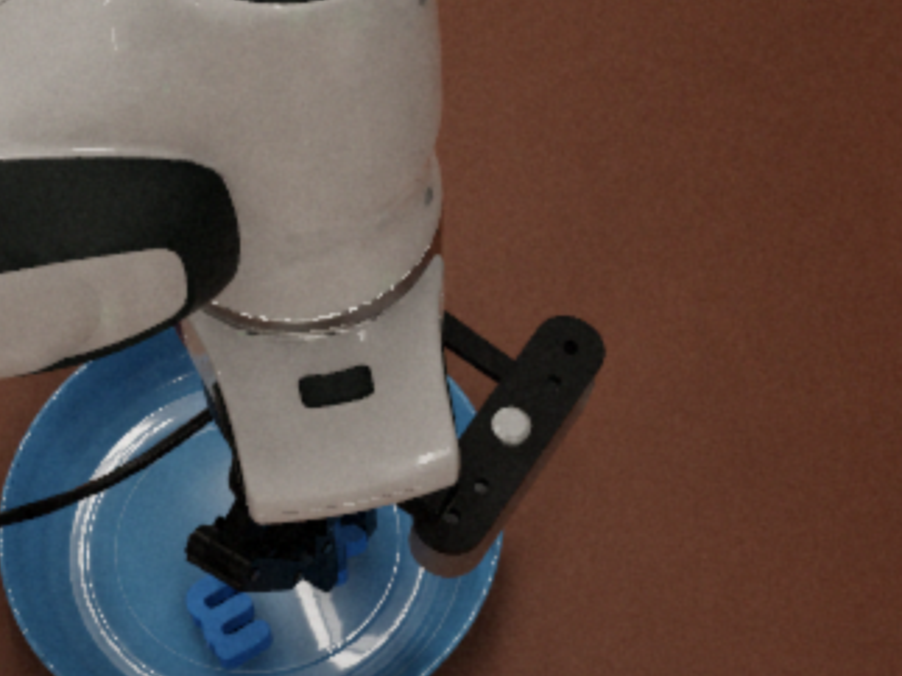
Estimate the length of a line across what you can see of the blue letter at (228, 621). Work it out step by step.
True span ≈ 3.8 cm
Edges: (201, 580), (254, 659)
Span in the image = √((254 - 201)² + (659 - 580)²) = 95 px
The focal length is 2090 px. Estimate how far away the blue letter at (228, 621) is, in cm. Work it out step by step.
Distance from the camera = focal length × true span / span in the image = 2090 × 3.8 / 95 = 83.6 cm
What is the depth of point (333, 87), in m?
0.522
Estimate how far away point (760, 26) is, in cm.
100.1
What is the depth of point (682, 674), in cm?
82.3
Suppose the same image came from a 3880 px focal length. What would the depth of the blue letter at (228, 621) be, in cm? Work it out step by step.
Distance from the camera = focal length × true span / span in the image = 3880 × 3.8 / 95 = 155.2 cm
